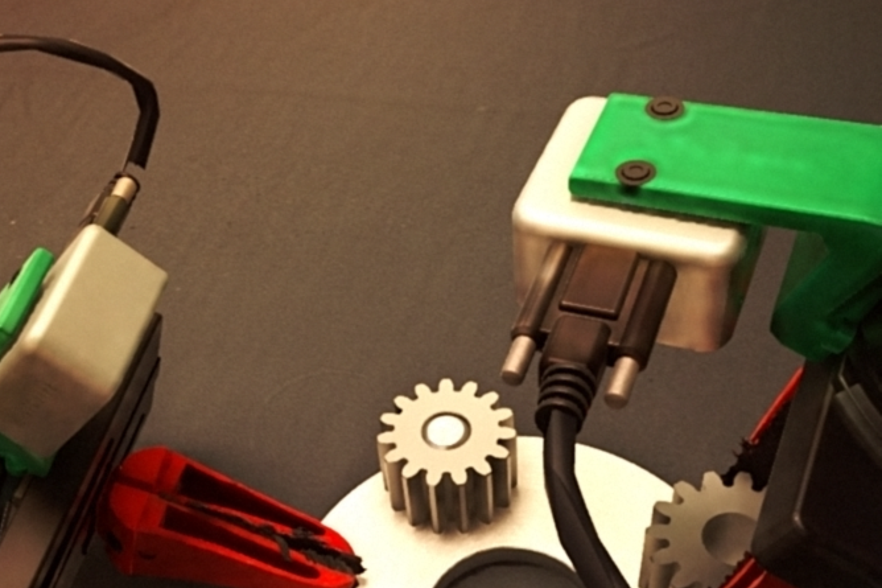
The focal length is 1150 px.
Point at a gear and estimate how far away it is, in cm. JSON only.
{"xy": [413, 467], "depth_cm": 33.9}
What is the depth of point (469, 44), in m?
0.534
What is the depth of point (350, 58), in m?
0.537
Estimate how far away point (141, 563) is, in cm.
33.4
